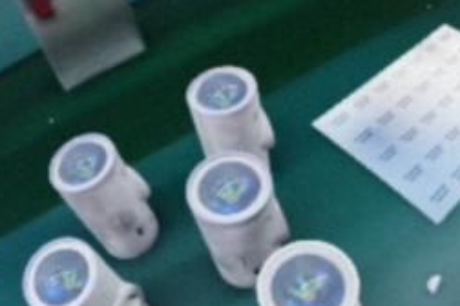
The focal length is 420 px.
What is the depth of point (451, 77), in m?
0.367
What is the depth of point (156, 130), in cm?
40.7
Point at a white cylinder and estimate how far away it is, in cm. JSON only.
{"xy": [234, 204], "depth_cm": 21.6}
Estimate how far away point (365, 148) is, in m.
0.337
